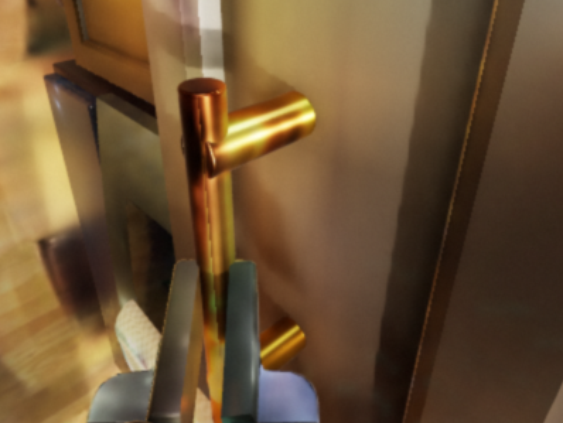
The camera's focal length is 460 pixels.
the surface at x=70, y=2 / the surface at x=292, y=133 distance (inches):
26.3
distance between the surface at x=132, y=249 and the surface at x=242, y=142 (inches):
24.9
the surface at x=132, y=249 camera distance (inches):
27.2
